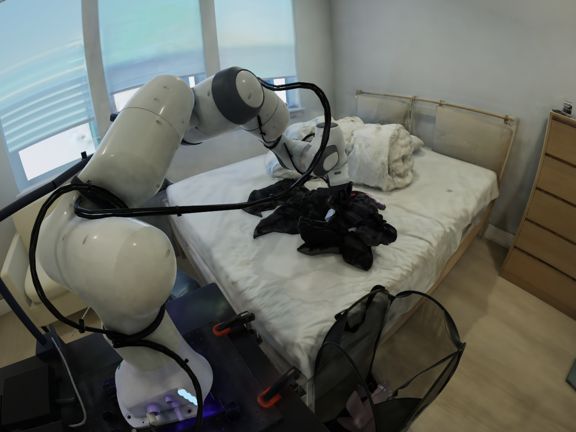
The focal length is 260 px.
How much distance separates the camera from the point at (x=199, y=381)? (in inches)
~15.8 inches
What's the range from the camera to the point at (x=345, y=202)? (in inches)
~37.2 inches
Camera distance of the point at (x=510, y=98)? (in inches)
~54.2 inches
